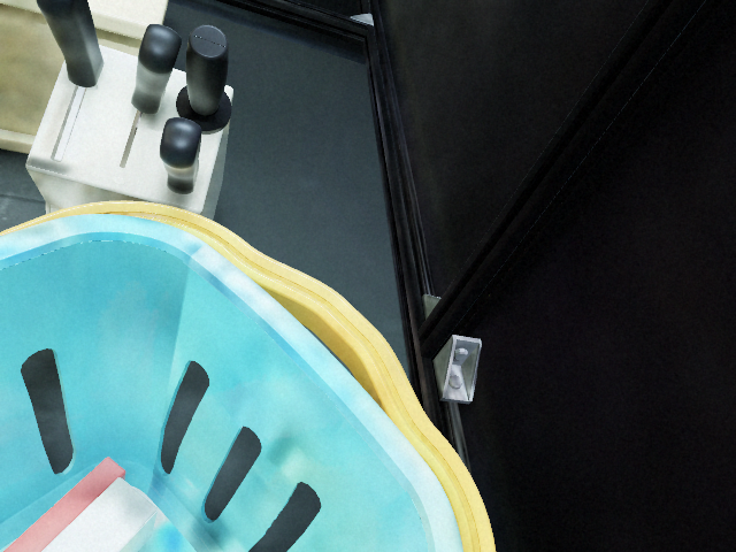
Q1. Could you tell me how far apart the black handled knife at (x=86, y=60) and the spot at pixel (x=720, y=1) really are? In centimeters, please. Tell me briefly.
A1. My estimate is 23.8 cm.

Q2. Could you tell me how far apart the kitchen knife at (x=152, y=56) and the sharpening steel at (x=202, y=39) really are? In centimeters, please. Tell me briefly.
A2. My estimate is 1.9 cm.

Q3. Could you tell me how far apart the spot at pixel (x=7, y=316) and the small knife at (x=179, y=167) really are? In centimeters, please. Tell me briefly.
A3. My estimate is 7.4 cm.

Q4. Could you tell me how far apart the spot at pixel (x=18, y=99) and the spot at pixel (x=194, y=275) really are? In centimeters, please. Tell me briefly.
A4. My estimate is 24.0 cm.

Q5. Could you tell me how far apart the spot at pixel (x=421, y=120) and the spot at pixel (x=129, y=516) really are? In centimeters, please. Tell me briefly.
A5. My estimate is 38.7 cm.

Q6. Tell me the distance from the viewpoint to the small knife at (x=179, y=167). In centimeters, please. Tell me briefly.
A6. Around 20.5 cm.

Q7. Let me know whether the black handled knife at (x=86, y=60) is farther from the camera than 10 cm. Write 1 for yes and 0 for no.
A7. 1

